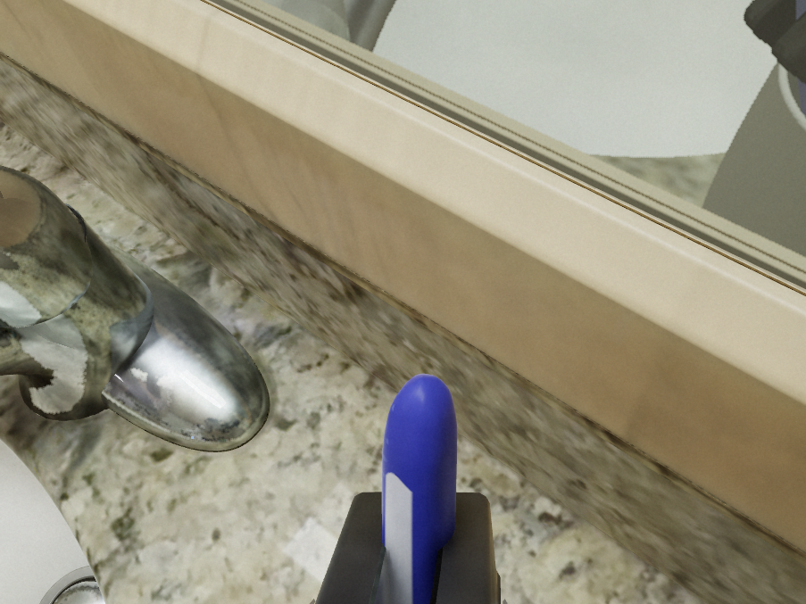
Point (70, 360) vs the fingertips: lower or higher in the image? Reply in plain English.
Point (70, 360) is higher in the image.
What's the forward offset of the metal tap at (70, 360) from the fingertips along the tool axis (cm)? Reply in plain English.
Close to 14 centimeters.
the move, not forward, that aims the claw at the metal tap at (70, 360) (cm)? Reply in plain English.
It needs 13 centimeters to the left and 0 centimeters up.
